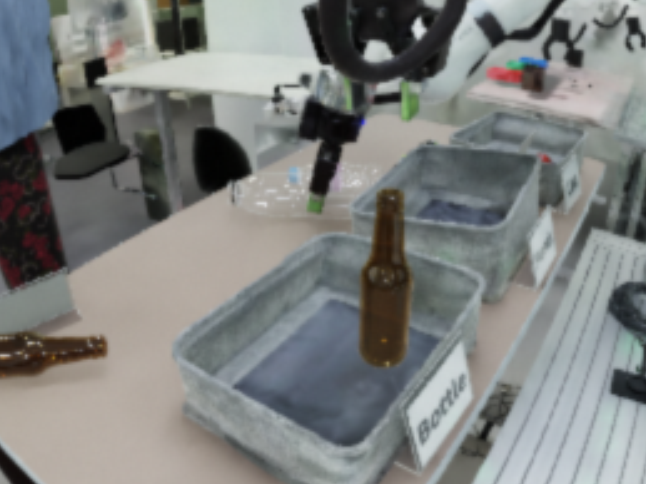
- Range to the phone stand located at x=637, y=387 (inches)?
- The distance between the lens and the phone stand located at x=637, y=387 is 28.1 in.
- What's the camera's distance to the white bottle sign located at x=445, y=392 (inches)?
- From where the picture was taken, the white bottle sign located at x=445, y=392 is about 19.4 in away.
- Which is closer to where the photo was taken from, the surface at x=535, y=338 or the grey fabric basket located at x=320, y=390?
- When the surface at x=535, y=338 and the grey fabric basket located at x=320, y=390 are compared by distance to the camera, the closer is the grey fabric basket located at x=320, y=390.
